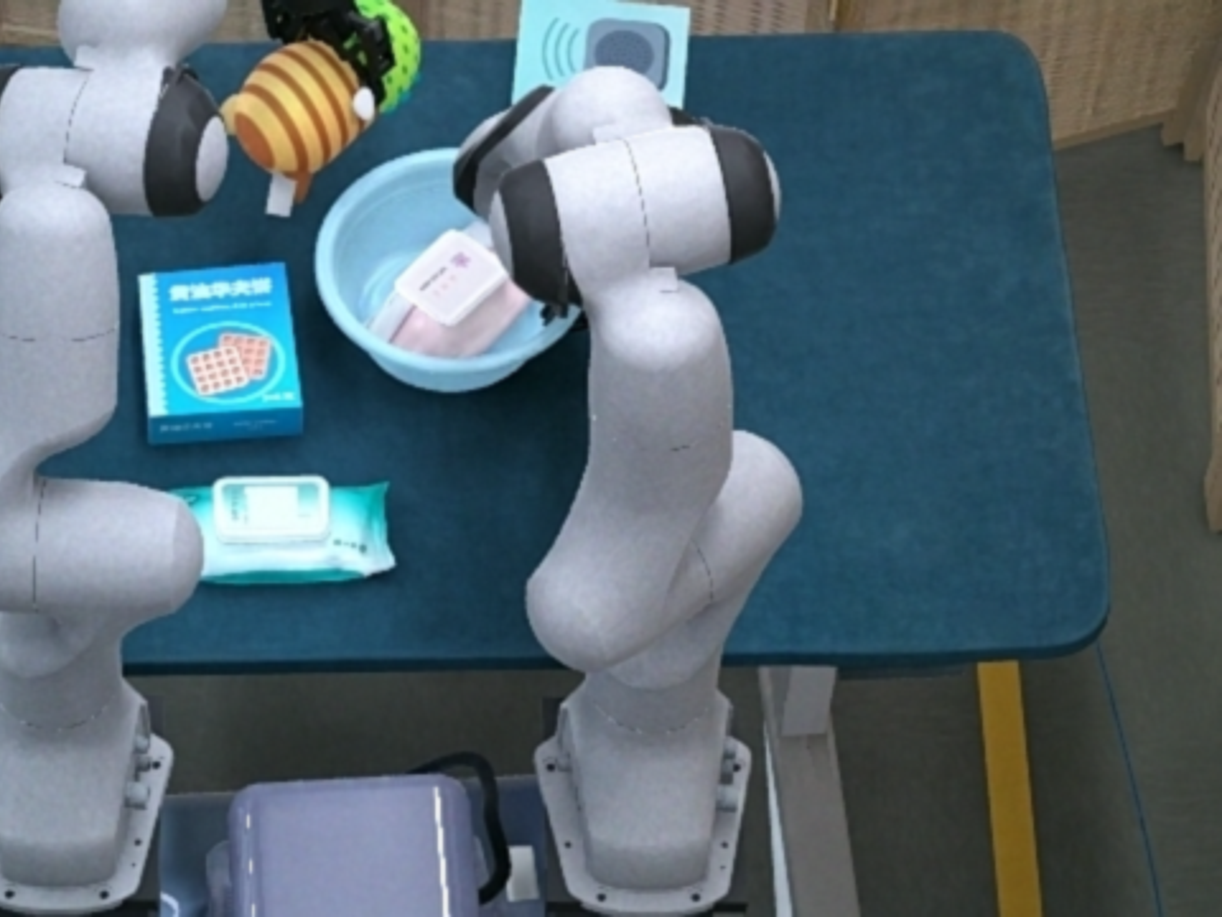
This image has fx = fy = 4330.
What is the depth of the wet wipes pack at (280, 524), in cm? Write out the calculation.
Real span ~ 9.5 cm
Edge pixels: (280, 476), (280, 583)
Span in pixels = 583 - 476 = 107 px
Distance = focal length * real span / span in pixels = 4330 * 9.5 / 107 = 384.4 cm
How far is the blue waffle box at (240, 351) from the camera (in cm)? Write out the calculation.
Real span ~ 13.7 cm
Edge pixels: (145, 358), (295, 348)
Span in pixels = sqrt((295 - 145)**2 + (358 - 348)**2) = 150 px
Distance = focal length * real span / span in pixels = 4330 * 13.7 / 150 = 395.5 cm
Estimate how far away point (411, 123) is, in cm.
416.1
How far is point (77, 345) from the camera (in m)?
3.356
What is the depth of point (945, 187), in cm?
412.4
